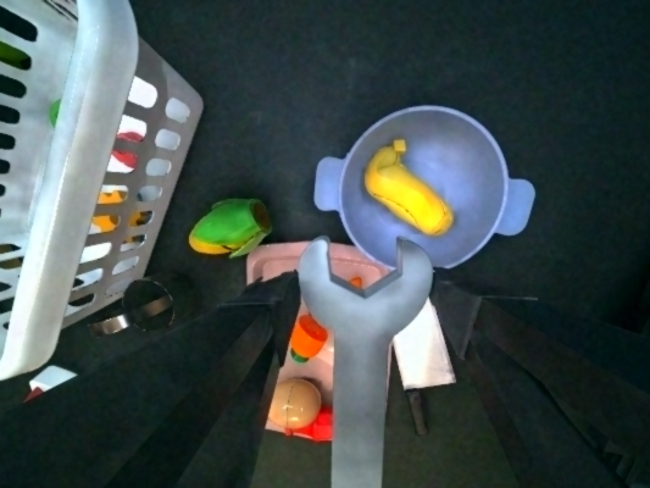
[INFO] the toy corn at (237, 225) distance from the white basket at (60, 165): 10 centimetres
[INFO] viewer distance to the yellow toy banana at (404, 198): 17 centimetres
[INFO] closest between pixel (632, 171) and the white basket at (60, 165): The white basket at (60, 165)
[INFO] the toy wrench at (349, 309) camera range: 8 centimetres
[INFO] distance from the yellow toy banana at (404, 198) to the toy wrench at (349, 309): 12 centimetres
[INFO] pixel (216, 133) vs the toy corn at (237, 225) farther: Pixel (216, 133)
